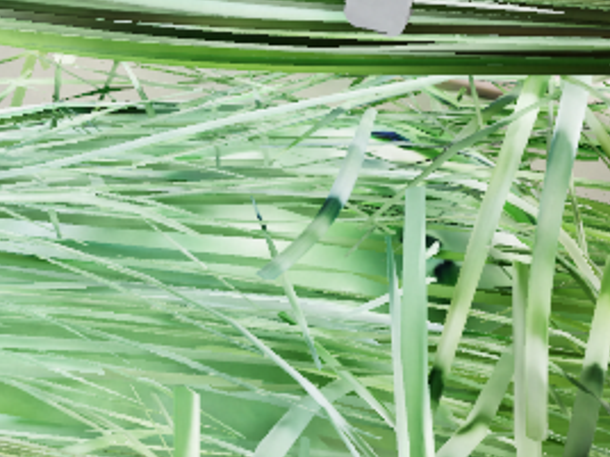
distance from camera to the point at (292, 237)? (in m) Answer: 1.24 m
How far away from the viewer does the point at (374, 7) sit? (in m) Answer: 1.12 m
I'd like the distance from the camera to the point at (231, 160). (in m) Answer: 1.27 m
At what distance from the camera does the point at (565, 289) appear? (in m) Answer: 1.27 m
Give the depth of the point at (508, 89) relative to the camera. (in m) Answer: 1.32 m
how far between the point at (374, 7) and the point at (103, 455)
(in m) Answer: 0.16 m
The point at (103, 455) is how far from the camera? (in m) Answer: 1.16 m
